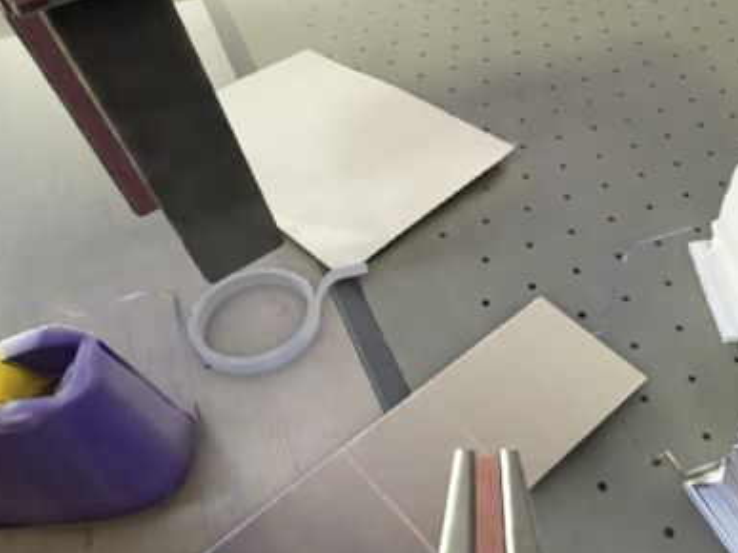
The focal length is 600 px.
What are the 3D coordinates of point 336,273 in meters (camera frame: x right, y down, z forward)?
(-0.016, 0.001, 0.467)

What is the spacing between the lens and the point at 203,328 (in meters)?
0.462

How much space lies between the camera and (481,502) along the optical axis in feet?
0.333

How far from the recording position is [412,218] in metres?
0.497

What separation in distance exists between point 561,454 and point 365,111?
39.5 centimetres

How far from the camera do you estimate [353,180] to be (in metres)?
0.540

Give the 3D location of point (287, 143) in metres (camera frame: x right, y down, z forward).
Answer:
(-0.063, -0.118, 0.589)

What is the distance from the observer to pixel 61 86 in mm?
181

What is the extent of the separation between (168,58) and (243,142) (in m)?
0.487

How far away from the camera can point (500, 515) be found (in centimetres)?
9.8

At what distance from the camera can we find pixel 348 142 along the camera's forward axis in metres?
0.578

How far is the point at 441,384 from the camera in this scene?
15.30 inches
